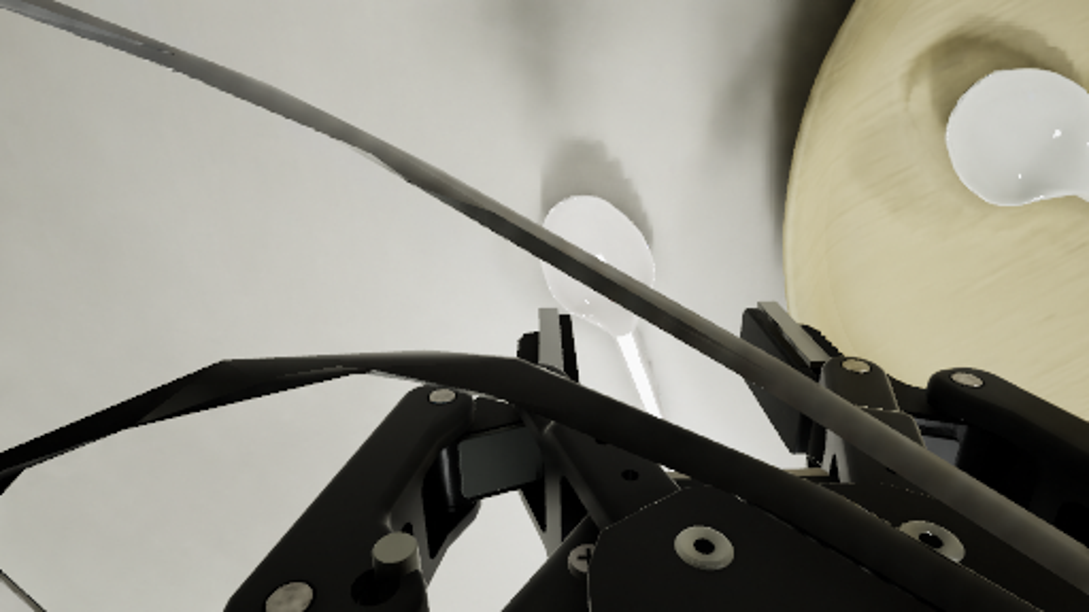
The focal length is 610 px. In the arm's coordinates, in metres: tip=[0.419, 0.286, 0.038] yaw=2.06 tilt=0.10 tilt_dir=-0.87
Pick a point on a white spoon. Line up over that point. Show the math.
White spoon: at (992, 141)
Going straight down, the gripper lands at: (640, 267)
Offset right in the picture ≈ 0.107 m
Offset up in the picture ≈ 0.043 m
Picture right, in the arm's axes = (cos(yaw), sin(yaw)) = (cos(2.06), sin(2.06)) = (-0.470, 0.883)
Picture up, in the arm's axes = (-sin(yaw), cos(yaw)) = (-0.883, -0.470)
Move = offset right · picture right + offset up · picture up = 0.107 · (-0.470, 0.883) + 0.043 · (-0.883, -0.470) = (-0.088, 0.074) m
Target = tip + move = (0.419, 0.286) + (-0.088, 0.074) = (0.331, 0.360) m
Length of the move = √((-0.088)² + 0.074²) = 0.115 m
Already lined up (within 0.02 m)? 0.115 ≥ 0.02, so no
